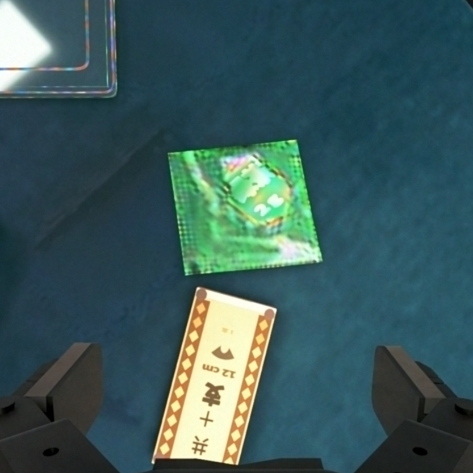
The green packet located at (x=248, y=188) measures 0.09 metres across.
From where the picture was taken, the green packet located at (x=248, y=188) is about 0.33 metres away.
